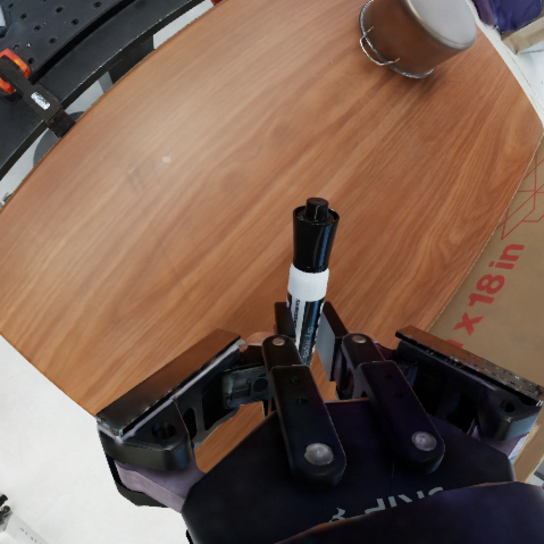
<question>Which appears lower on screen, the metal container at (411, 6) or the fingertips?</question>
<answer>the fingertips</answer>
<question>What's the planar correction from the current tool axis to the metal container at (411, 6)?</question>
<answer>10.3 cm to the right and 21.2 cm up</answer>
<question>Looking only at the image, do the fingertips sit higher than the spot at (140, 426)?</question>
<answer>yes</answer>
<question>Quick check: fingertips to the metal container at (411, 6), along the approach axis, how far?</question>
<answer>10.5 cm</answer>
